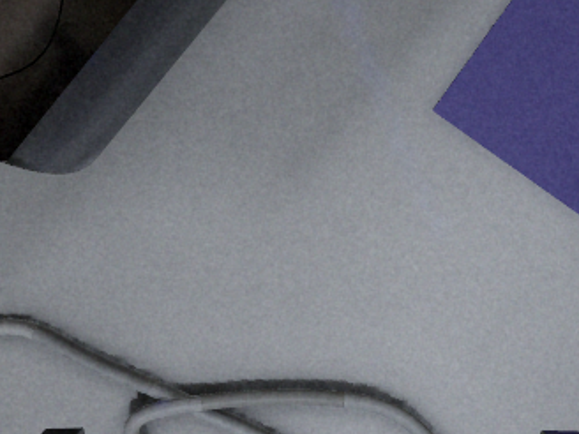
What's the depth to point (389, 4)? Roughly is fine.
43 centimeters.
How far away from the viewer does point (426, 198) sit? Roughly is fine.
43 centimeters.
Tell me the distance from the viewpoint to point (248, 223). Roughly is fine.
43 centimeters.
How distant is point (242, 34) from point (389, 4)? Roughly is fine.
7 centimeters.
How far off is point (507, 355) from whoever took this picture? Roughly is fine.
43 centimeters.
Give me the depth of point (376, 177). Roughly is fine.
43 centimeters.
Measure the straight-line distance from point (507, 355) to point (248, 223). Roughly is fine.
14 centimeters.
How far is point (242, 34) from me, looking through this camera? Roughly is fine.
43 centimeters.
